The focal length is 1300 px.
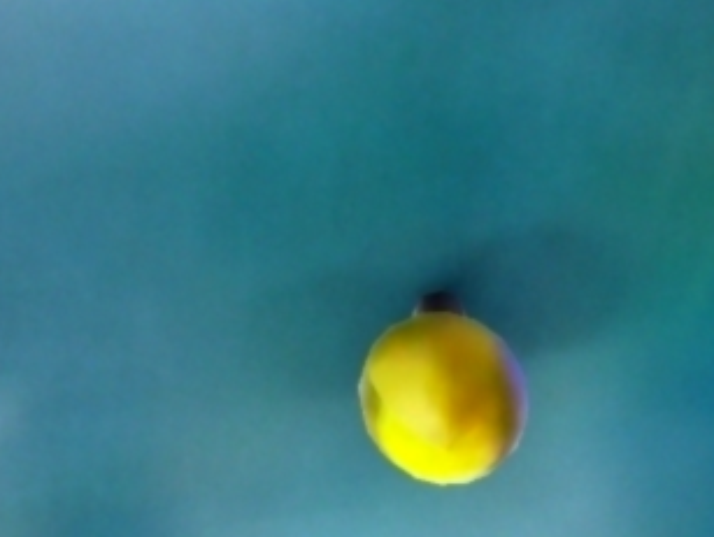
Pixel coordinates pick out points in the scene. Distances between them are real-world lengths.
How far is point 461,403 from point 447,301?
0.095 feet

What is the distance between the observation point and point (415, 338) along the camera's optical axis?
155mm

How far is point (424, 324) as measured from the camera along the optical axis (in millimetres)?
157

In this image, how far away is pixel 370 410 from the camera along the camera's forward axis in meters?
0.155

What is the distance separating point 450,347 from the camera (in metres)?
0.153

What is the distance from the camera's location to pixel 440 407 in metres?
0.149

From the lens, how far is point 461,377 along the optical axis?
0.150 metres

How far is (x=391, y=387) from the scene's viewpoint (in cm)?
15.2

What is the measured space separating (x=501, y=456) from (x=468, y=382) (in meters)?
0.011

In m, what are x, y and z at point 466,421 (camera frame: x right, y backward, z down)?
(0.013, -0.149, 0.018)

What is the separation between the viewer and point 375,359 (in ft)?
0.515

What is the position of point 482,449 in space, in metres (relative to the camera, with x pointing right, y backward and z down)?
(0.015, -0.151, 0.021)
